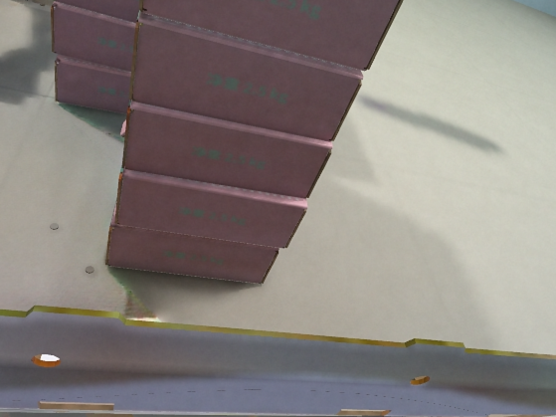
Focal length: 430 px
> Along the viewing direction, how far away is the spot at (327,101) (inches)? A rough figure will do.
Roughly 20 inches from the viewpoint.
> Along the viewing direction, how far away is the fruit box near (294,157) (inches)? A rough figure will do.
Roughly 22 inches from the viewpoint.
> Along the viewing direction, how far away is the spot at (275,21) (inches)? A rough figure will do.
Roughly 17 inches from the viewpoint.
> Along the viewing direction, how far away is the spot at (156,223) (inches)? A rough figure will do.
Roughly 23 inches from the viewpoint.
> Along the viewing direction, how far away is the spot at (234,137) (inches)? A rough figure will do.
Roughly 20 inches from the viewpoint.
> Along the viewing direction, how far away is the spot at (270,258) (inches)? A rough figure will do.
Roughly 27 inches from the viewpoint.
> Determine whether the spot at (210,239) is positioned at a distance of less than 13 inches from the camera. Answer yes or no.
no
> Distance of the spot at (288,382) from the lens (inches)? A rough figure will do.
Its depth is about 9 inches.
